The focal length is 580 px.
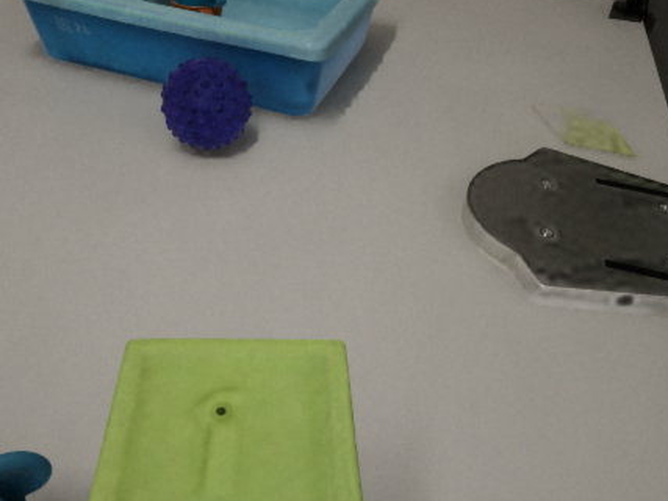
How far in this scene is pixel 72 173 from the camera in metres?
0.523

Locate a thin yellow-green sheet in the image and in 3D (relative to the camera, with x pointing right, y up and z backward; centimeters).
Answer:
[574,122], at (26.2, 14.0, -64.6)

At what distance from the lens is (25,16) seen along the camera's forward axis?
76.0 cm

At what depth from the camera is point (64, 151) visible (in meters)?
0.546

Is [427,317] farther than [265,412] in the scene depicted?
Yes

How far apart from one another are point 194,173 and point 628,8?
0.714 m

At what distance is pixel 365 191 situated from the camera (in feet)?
1.754

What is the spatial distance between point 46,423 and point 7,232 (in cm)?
19.1

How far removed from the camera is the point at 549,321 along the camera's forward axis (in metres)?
0.438

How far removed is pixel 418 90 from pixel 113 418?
62.0 cm

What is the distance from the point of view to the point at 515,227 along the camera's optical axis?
1.573 feet

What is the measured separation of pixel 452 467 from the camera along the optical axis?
34.9 cm

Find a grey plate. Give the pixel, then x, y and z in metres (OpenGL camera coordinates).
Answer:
(607,243), at (0.217, 0.006, -0.474)

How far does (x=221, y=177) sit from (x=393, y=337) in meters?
0.229

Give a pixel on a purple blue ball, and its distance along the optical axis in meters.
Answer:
(210, 107), 0.510 meters

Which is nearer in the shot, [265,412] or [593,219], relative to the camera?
[265,412]

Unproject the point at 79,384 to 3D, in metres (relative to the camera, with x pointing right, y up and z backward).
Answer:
(-0.165, -0.087, -0.366)

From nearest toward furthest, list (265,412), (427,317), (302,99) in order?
(265,412) → (427,317) → (302,99)

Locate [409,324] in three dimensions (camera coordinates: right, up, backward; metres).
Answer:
(0.054, -0.054, -0.425)

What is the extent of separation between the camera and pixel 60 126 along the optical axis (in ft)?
1.891
